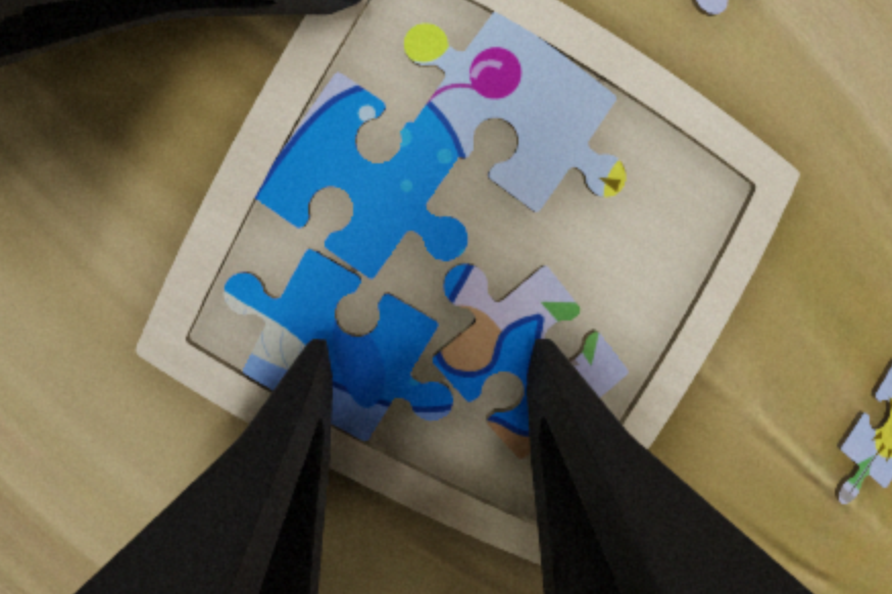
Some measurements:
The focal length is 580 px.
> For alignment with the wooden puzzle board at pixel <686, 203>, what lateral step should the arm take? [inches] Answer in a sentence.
The side offset from the fingertips to the wooden puzzle board at pixel <686, 203> works out to 2.2 in right.
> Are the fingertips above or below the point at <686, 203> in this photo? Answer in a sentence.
The fingertips appear below the point at <686, 203> in the photo.
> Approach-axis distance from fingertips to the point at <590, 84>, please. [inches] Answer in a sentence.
Looking down the gripper's axis, the fingertips are behind the point at <590, 84> by 1.3 in.
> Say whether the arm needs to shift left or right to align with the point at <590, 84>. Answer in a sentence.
The point at <590, 84> lies to the gripper's right.
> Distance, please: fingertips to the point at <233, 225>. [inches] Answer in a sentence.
From the end effector fingertips to the point at <233, 225> it is 1.9 in.
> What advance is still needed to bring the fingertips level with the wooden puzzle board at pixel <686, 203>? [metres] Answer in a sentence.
Depth-wise, along the approach, the wooden puzzle board at pixel <686, 203> lies in front of the fingers by 0.021 m.
